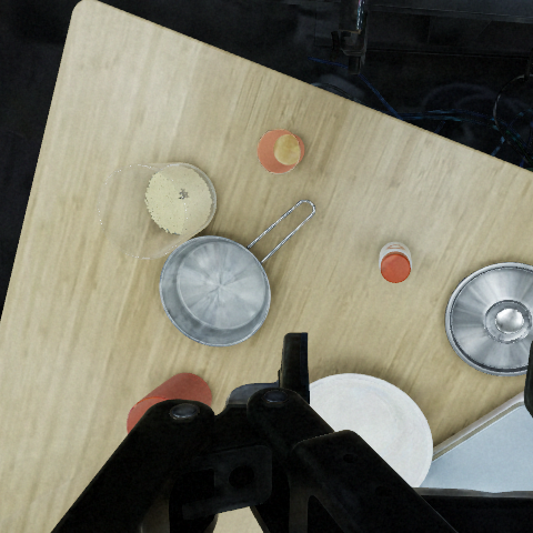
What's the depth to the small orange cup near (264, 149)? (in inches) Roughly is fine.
It's roughly 21 inches from the lens.

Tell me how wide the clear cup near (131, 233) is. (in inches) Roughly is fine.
Around 5 inches across.

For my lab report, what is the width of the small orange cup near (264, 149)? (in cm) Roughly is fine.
The small orange cup near (264, 149): about 4 centimetres.

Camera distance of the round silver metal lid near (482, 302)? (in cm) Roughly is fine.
Approximately 55 centimetres.

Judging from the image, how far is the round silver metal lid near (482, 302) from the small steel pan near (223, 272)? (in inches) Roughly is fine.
About 11 inches apart.

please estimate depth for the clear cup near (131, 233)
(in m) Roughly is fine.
Depth: 0.54 metres.

